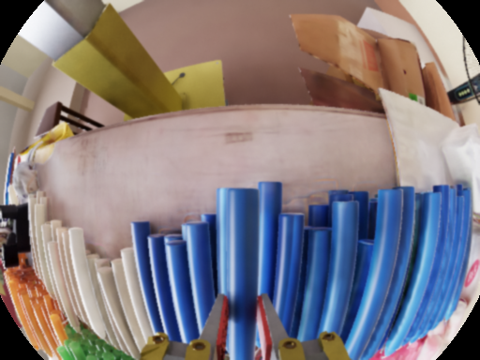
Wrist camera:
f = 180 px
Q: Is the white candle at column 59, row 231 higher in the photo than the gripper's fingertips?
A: yes
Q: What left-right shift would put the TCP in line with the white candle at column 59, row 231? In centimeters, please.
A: left: 31.1 cm
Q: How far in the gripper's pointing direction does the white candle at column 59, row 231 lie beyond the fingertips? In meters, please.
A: 0.079 m
